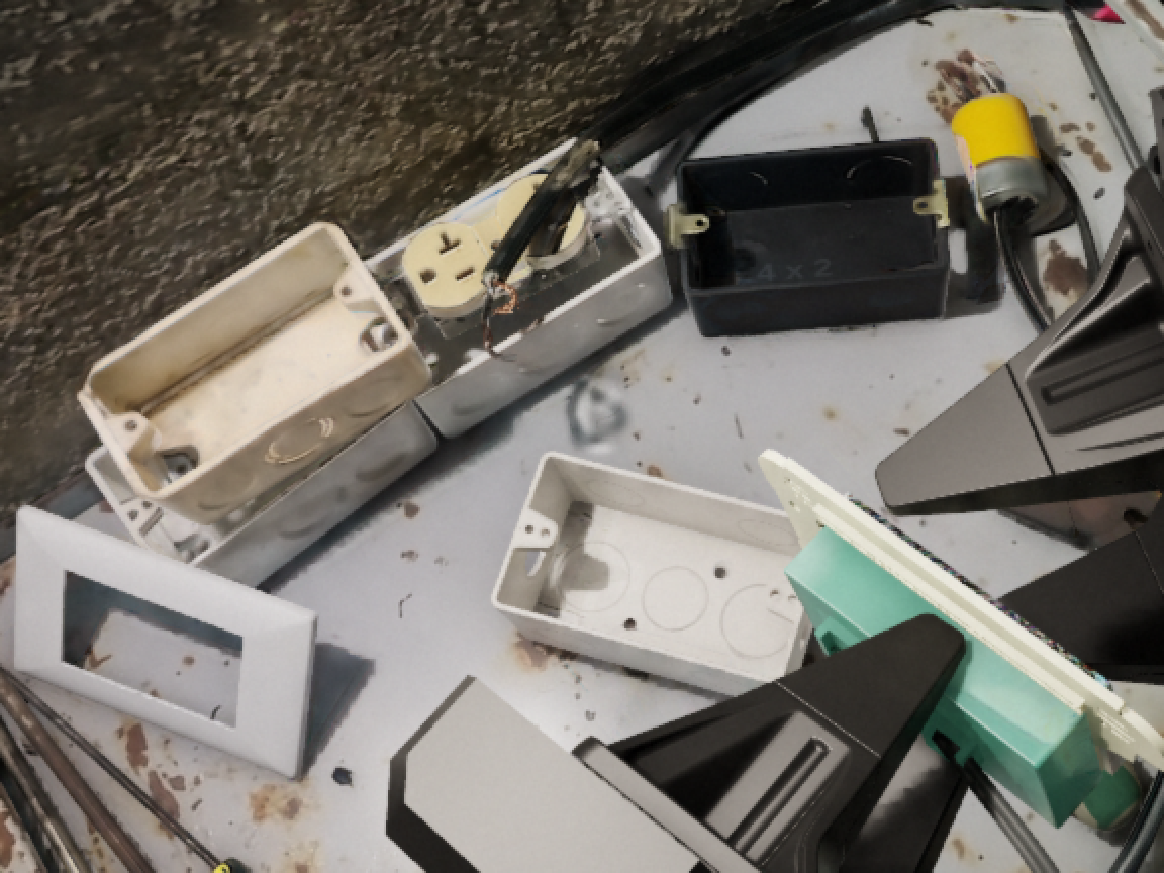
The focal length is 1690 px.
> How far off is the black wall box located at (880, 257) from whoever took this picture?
66.6 cm.
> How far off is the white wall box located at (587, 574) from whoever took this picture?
62.8 cm.
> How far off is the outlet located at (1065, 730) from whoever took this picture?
32.6 cm.
